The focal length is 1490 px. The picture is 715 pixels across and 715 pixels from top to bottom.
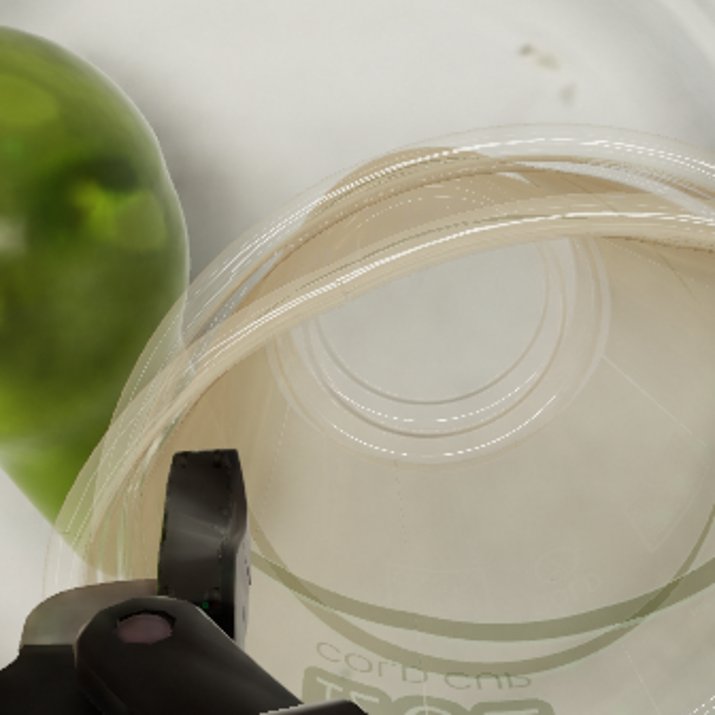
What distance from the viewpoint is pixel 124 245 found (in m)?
0.21

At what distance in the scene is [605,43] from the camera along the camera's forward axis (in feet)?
0.85

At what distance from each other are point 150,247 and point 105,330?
1.5 cm

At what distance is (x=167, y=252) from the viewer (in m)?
0.22

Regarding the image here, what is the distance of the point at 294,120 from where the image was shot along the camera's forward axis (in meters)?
0.26

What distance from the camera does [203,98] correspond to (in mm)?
259

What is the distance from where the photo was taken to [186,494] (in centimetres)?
15.1

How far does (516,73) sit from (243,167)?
0.162 ft

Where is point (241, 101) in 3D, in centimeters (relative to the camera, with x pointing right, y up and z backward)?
(-2.0, 4.4, -25.9)

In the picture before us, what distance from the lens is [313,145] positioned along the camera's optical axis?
263 millimetres

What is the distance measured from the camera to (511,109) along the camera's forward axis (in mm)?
263

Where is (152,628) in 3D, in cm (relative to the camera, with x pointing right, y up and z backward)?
(-1.7, -2.2, -11.9)
